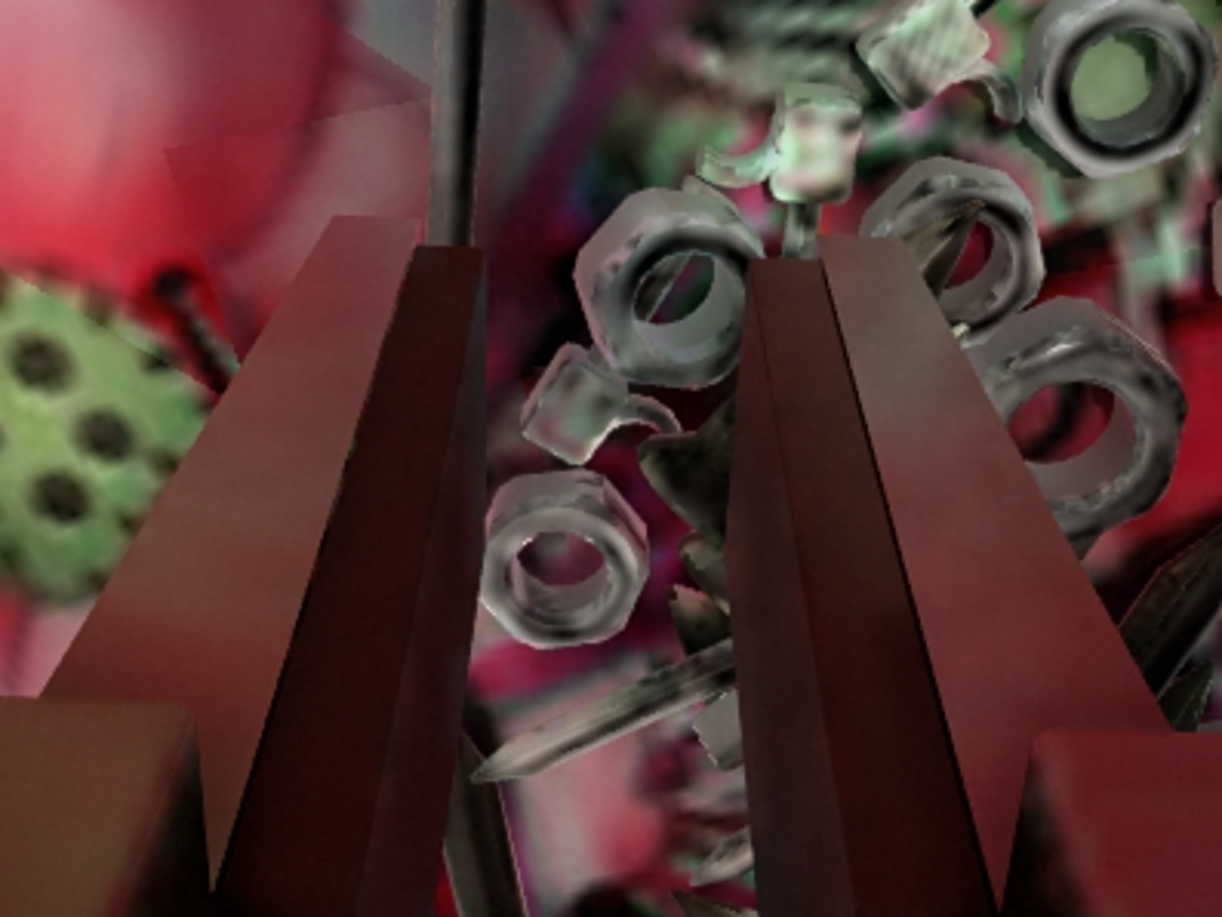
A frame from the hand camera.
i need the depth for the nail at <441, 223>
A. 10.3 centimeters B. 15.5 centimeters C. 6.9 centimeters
A. 10.3 centimeters
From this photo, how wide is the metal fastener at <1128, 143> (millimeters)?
10 millimeters
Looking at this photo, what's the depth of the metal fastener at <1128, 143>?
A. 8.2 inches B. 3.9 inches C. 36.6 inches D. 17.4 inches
B. 3.9 inches
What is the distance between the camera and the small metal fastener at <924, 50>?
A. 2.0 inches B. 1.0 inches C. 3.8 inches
C. 3.8 inches
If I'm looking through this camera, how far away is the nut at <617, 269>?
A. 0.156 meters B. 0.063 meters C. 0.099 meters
C. 0.099 meters
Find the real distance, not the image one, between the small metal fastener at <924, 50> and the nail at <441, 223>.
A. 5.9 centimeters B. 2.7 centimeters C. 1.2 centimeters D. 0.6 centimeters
B. 2.7 centimeters
